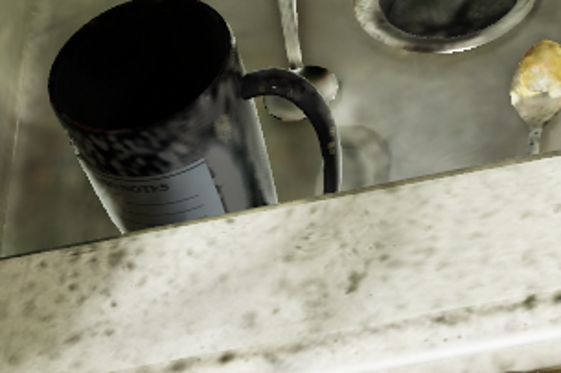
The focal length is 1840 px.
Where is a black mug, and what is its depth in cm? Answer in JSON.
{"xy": [142, 147], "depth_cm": 81.3}
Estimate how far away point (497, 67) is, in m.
1.027
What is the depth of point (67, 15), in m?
1.120
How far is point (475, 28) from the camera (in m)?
1.093
